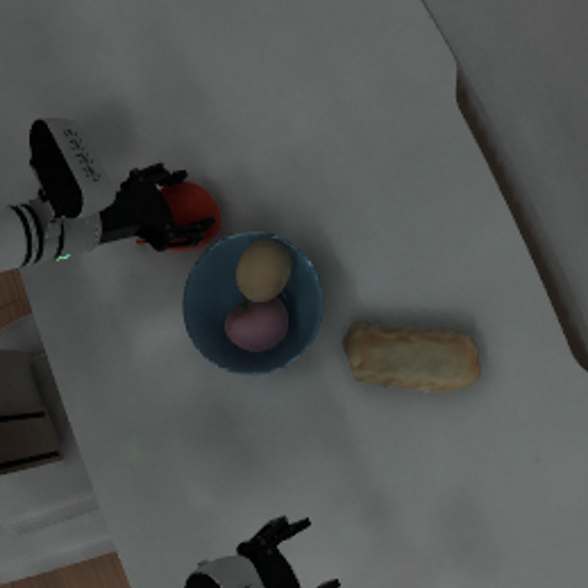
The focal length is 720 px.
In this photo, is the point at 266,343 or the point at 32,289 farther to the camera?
the point at 32,289

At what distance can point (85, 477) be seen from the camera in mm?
1239

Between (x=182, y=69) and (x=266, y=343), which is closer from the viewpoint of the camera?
(x=266, y=343)

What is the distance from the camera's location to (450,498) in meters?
0.765

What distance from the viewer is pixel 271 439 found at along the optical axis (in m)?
0.804

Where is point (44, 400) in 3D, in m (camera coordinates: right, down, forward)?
(-0.457, 0.199, 1.266)

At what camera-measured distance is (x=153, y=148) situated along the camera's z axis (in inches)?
33.85

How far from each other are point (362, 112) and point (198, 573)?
0.573 meters

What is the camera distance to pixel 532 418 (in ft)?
2.487

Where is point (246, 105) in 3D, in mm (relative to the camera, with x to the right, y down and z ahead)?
(-54, -225, 845)

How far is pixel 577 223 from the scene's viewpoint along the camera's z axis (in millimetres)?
632

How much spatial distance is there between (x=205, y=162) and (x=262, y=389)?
10.85 inches

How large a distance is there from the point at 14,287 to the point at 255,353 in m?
1.099

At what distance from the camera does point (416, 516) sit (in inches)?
30.26

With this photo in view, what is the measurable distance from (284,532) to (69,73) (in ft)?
2.111

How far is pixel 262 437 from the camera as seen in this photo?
2.643ft

